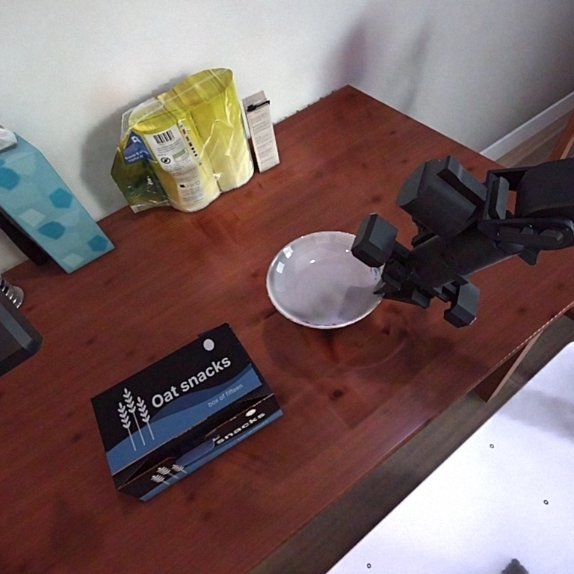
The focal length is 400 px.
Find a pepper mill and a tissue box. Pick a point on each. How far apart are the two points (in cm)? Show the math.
Pepper mill: at (19, 237), depth ≈ 83.0 cm
Tissue box: at (72, 241), depth ≈ 82.0 cm
Gap in the image plane ≈ 11.5 cm
Depth gap = 83.0 − 82.0 = 1.0 cm
Distance = √(gap in the image plane² + depth gap²) = √(11.5² + 1.0²) = 11.5 cm
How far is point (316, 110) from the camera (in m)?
1.06
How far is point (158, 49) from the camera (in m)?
0.81
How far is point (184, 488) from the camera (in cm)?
57.0
